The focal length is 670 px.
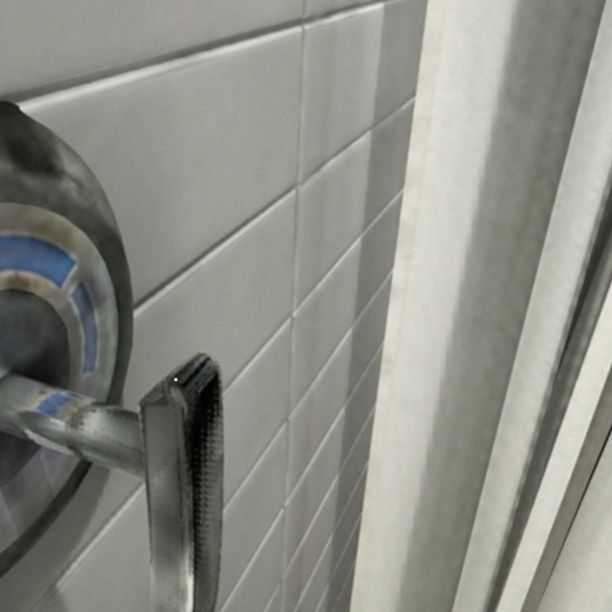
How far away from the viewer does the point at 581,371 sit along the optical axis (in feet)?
1.09

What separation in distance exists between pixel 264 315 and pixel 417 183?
0.13m

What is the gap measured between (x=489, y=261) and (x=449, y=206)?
0.05 meters

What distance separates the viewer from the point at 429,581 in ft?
1.93

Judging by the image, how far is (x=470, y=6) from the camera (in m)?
0.34

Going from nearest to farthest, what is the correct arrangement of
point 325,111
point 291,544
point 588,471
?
point 325,111
point 588,471
point 291,544

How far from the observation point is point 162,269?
23.1cm

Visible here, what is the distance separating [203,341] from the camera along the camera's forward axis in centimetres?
27.1

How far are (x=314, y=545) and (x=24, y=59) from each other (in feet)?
1.54

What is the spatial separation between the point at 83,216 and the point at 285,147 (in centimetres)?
14.5

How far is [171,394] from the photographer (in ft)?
0.39

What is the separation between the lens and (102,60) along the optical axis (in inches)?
7.03

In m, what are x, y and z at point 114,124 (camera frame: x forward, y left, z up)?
(0.189, 0.052, 0.050)

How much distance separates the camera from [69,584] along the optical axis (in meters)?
0.23

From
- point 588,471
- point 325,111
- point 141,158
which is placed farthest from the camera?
point 588,471

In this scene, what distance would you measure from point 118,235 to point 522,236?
0.988ft

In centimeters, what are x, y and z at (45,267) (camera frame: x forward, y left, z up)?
(16.2, 6.0, 0.9)

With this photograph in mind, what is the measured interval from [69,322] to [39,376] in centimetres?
1.7

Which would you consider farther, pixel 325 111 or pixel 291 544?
pixel 291 544

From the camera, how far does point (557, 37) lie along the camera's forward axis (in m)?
0.36

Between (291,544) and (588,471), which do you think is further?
(291,544)

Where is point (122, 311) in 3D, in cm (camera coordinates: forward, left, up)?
(19.5, 5.2, -0.2)
